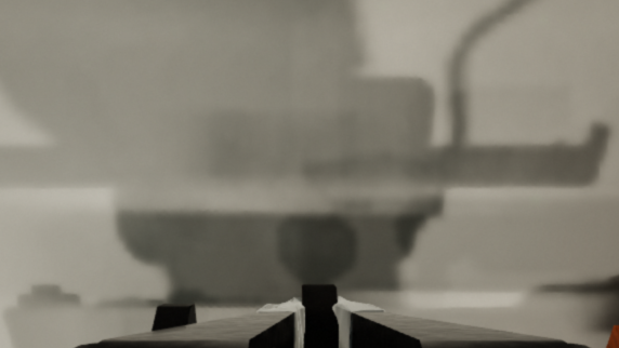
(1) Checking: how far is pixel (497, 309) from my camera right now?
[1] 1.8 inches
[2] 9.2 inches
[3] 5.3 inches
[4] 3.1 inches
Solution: [2] 9.2 inches
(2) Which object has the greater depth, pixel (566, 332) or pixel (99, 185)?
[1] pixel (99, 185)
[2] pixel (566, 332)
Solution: [2] pixel (566, 332)
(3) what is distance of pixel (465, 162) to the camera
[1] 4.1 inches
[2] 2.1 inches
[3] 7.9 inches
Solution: [3] 7.9 inches
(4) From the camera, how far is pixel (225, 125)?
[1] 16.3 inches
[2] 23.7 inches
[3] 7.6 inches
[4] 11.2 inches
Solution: [3] 7.6 inches
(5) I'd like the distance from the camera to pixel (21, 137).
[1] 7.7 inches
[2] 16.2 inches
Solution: [1] 7.7 inches
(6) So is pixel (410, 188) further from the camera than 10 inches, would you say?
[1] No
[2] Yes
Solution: [1] No
